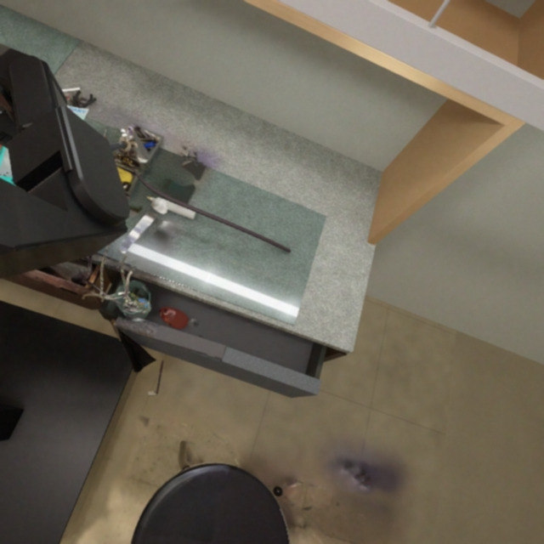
Input: depth from camera for the white glue tube at (164,206)
Output: Around 80.8 centimeters.
Input: Along the viewing direction, how far away is the round green parts tub at (135,284)?
Output: 81.6 centimeters, roughly.
Input: Compare the depth of the point at (76,361) and the red container at (166,314); which is closer to the camera?
Output: That's the red container at (166,314).
Input: The silver foil strip at (141,229) is how far from the camera?
Output: 78.4 centimeters from the camera.
Input: How far is the point at (285,543) from me, looking through this camera?
Output: 89.5 centimeters or so.
Input: Tell me if the point at (53,354) is nearer to the camera than 50 centimeters. Yes or no?
Output: No.
Input: What's the camera's distance to the point at (294,379)?
Output: Depth: 82.8 centimeters.
Input: Can you estimate how far the round green parts tub at (135,284) is from the point at (2,208)?
Output: Just about 50.8 centimeters.
